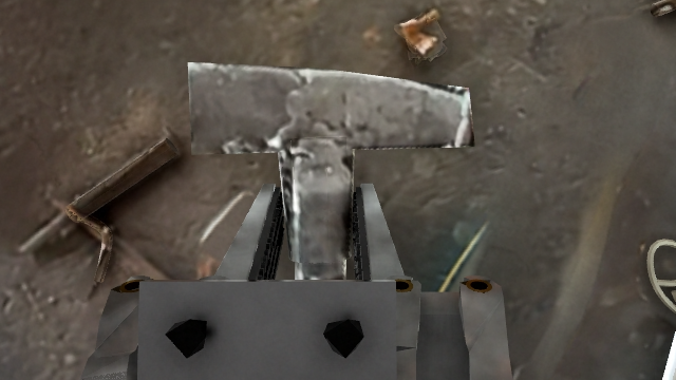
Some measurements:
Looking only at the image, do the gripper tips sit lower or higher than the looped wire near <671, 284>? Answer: Higher.
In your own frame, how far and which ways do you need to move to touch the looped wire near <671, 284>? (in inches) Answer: Right 5.9 inches, down 1.6 inches and forward 0.7 inches.
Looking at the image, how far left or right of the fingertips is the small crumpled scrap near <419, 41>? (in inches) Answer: Right 1.6 inches.
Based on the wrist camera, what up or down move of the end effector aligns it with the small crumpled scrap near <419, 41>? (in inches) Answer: Up 2.3 inches.
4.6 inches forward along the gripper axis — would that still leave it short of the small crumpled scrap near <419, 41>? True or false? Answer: False.
